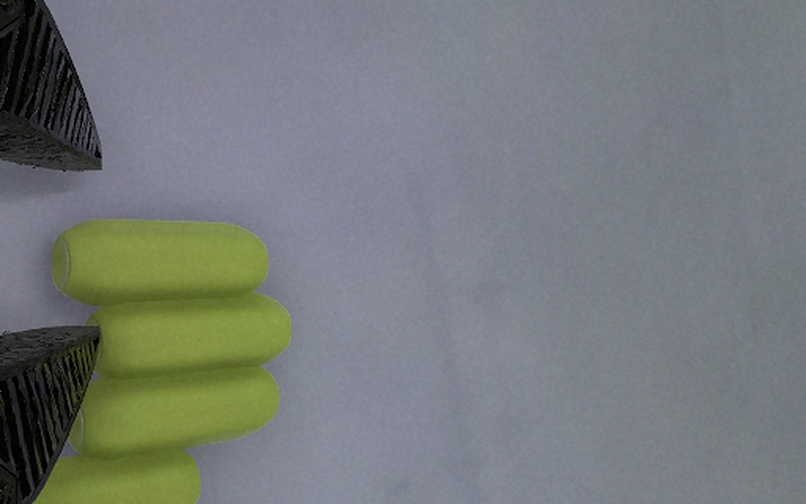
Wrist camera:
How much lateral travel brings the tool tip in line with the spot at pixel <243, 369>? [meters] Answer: Roughly 0.030 m right for the spot at pixel <243, 369>.
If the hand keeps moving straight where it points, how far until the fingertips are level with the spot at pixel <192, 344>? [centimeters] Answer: 1.0 cm forward.
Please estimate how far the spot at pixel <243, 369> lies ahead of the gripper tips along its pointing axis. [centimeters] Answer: 2.7 cm along the approach axis.
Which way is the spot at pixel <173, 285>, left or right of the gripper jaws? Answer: For the spot at pixel <173, 285>, it's right.
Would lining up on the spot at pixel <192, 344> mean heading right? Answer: Yes.
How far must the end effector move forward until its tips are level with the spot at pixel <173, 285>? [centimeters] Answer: Roughly 0.8 cm.
